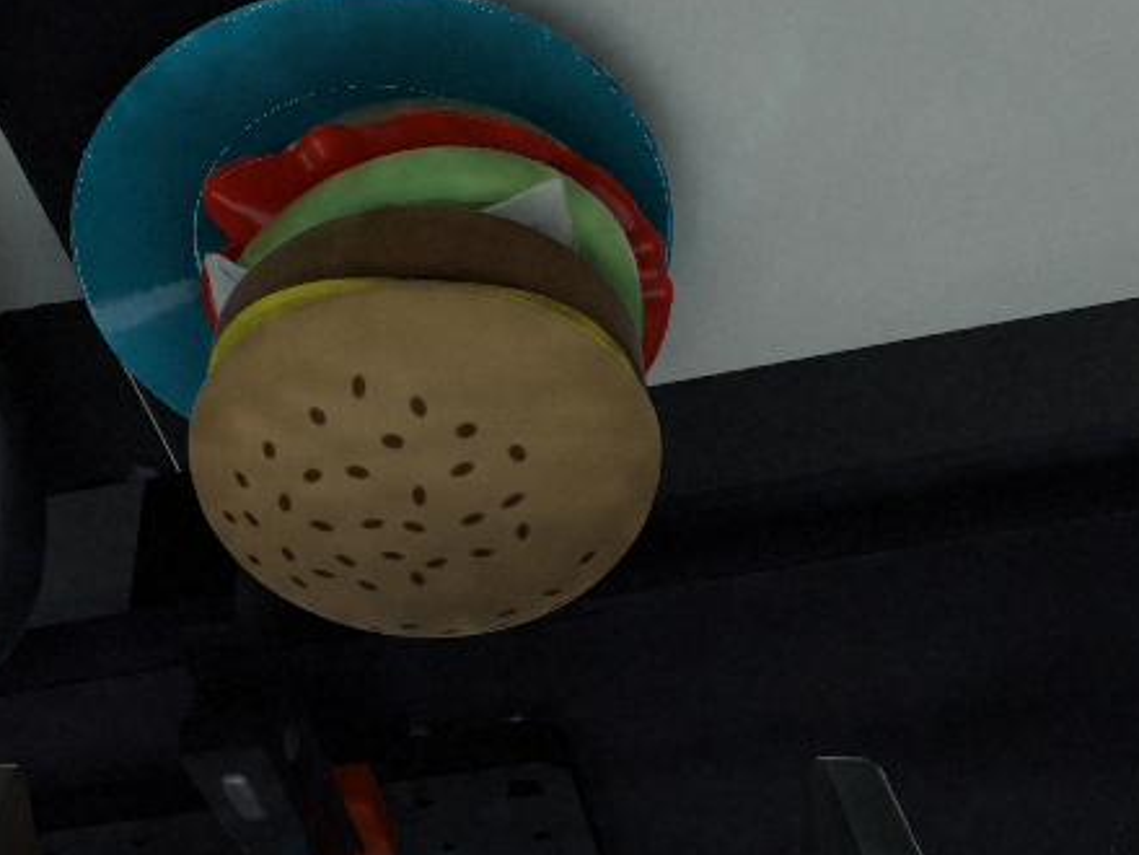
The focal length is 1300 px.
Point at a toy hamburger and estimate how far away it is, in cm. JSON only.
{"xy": [451, 244], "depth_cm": 17.3}
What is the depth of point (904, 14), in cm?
19.3
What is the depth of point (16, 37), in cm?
19.4
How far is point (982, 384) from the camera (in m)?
1.361
